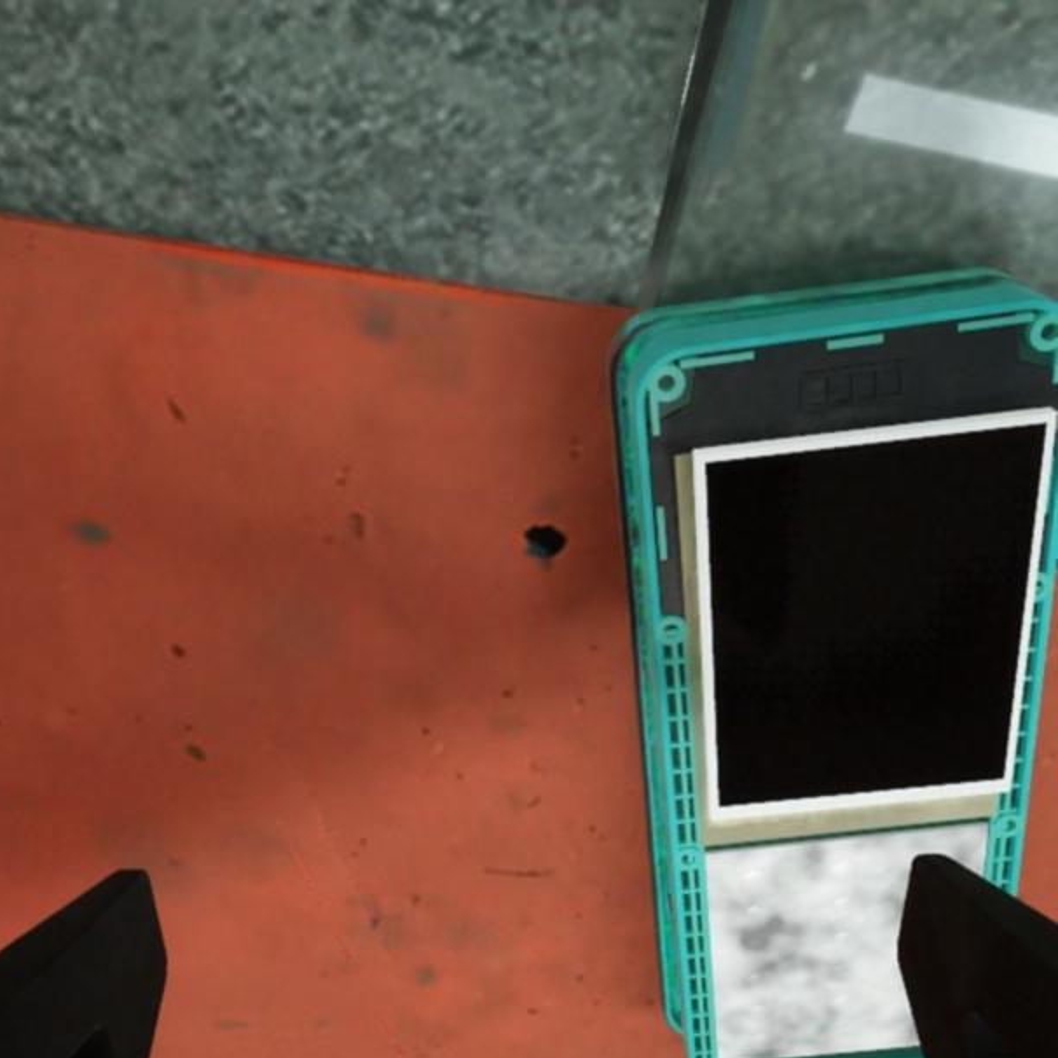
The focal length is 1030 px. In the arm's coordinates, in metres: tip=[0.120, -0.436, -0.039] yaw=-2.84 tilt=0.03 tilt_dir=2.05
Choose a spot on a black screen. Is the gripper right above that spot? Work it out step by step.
Black screen: at (905, 625)
Going straight down, the gripper lands at: (520, 655)
Error right in the image ~ 0.047 m
Error up in the image ~ 0.015 m
Image right, in the arm's axes = (cos(yaw), sin(yaw)) = (cos(-2.84), sin(-2.84)) = (-0.955, -0.297)
Image up, in the arm's axes = (-sin(yaw), cos(yaw)) = (0.297, -0.955)
Move = error right * image right + error up * image up = 0.047 * (-0.955, -0.297) + 0.015 * (0.297, -0.955) = (-0.040, -0.028) m
Target = tip + move = (0.120, -0.436) + (-0.040, -0.028) = (0.080, -0.464) m
Length of the move = sqrt((-0.040)**2 + (-0.028)**2) = 0.049 m
Lined up (within 0.02 m)? 0.049 >= 0.02, so no
